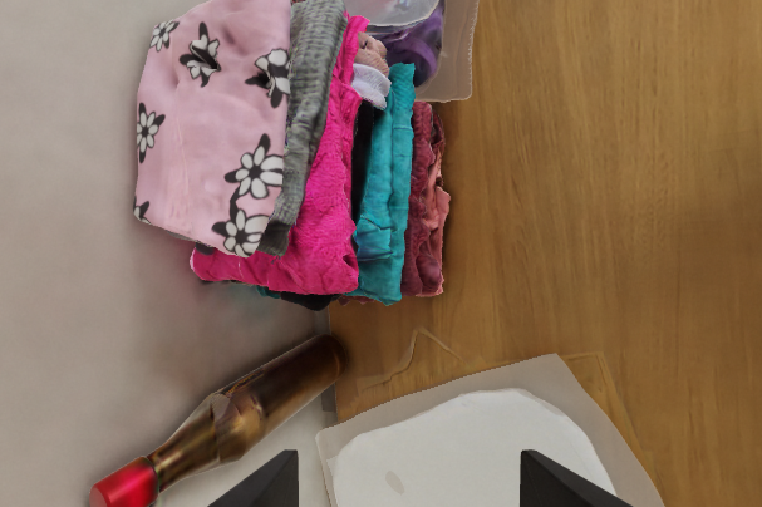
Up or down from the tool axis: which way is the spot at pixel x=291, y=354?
down
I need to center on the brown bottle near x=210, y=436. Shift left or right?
left
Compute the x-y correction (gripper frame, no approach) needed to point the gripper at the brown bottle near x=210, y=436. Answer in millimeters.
left: 139 mm / down: 118 mm
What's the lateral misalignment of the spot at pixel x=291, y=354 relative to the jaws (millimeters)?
left: 105 mm
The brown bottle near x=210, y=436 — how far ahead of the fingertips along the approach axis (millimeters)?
174 mm
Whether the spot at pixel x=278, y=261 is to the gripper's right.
no
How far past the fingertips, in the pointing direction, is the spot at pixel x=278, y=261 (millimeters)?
160 mm
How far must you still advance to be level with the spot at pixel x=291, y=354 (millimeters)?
271 mm
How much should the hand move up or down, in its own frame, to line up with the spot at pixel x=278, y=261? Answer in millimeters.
up: 18 mm
